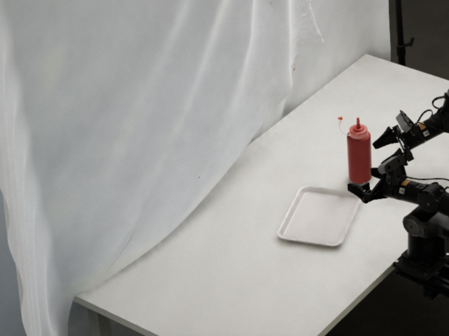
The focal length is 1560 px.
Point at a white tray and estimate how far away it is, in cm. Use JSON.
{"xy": [314, 213], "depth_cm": 444.0}
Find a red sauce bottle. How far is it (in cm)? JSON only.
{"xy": [362, 168], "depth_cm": 452.6}
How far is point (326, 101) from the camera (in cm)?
494.8
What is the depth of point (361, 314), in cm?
519.3
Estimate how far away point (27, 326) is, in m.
3.375
